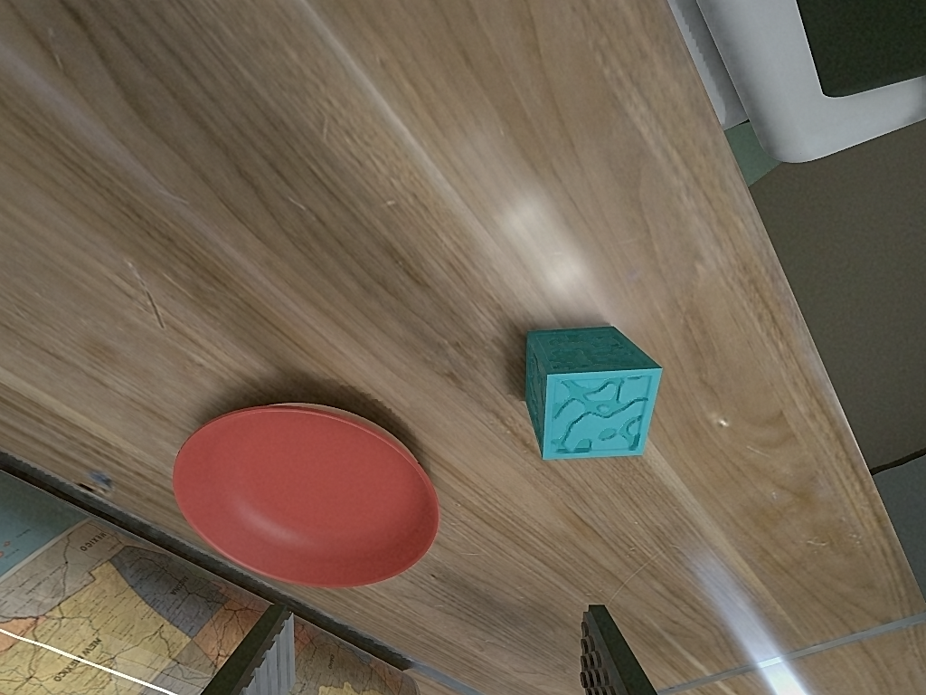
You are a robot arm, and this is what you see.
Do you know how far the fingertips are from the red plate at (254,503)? The red plate at (254,503) is 206 mm away.
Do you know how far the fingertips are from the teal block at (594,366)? The teal block at (594,366) is 110 mm away.
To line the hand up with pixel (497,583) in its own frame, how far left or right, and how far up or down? The gripper should go 40 mm right and 143 mm down.
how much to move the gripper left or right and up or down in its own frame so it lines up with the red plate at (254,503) Shift 152 mm left and 40 mm down.
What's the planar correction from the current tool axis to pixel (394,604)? The alignment correction needed for pixel (394,604) in the end effector's frame is 60 mm left and 178 mm down.
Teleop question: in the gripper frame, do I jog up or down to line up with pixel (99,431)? For pointing at pixel (99,431), the required vertical shift in the end effector's frame is up.
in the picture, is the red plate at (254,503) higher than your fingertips Yes.
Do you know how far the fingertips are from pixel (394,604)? Pixel (394,604) is 271 mm away.
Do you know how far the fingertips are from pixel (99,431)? Pixel (99,431) is 271 mm away.
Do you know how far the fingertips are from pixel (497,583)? Pixel (497,583) is 234 mm away.
